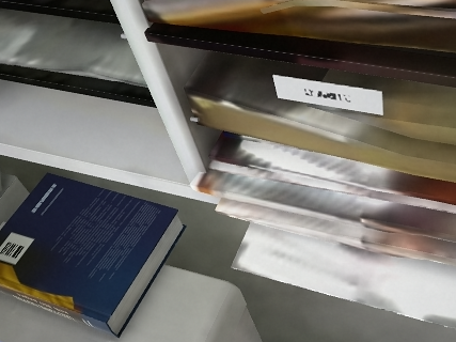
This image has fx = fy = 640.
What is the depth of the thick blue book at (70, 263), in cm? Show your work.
Real size ≈ 19.4 cm
Edge pixels: (52, 313), (100, 187)
Apparent size = sqrt((100 - 52)^2 + (313 - 187)^2) = 135 px
Distance = focal length * real size / apparent size = 640 * 19.4 / 135 = 92.0 cm
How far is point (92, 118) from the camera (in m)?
0.498
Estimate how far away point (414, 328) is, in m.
1.191
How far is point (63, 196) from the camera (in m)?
0.937
